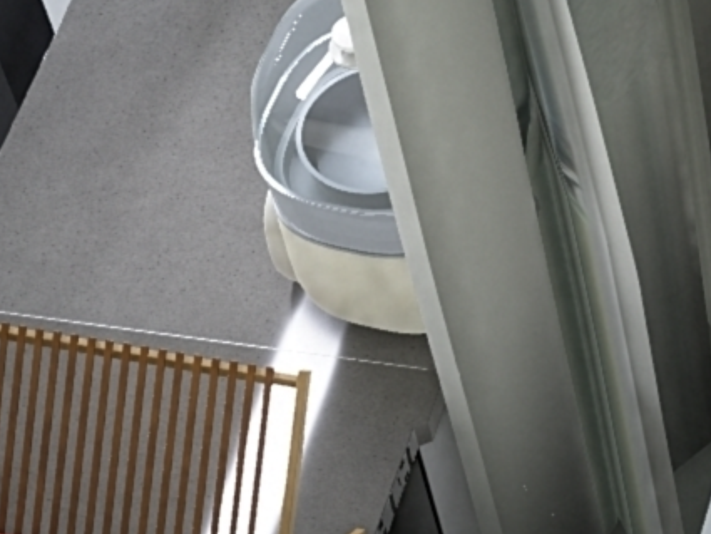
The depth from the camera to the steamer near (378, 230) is 3.47 meters.
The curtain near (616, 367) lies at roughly 3.94 meters from the camera.
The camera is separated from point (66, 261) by 3.81 meters.
